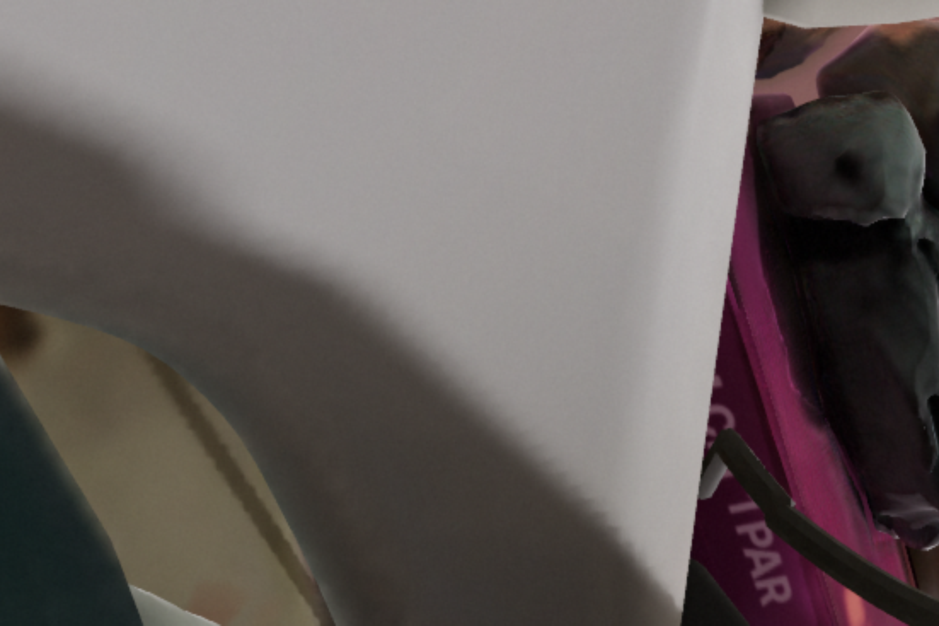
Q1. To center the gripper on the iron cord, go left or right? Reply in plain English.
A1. Right, judging by the image.

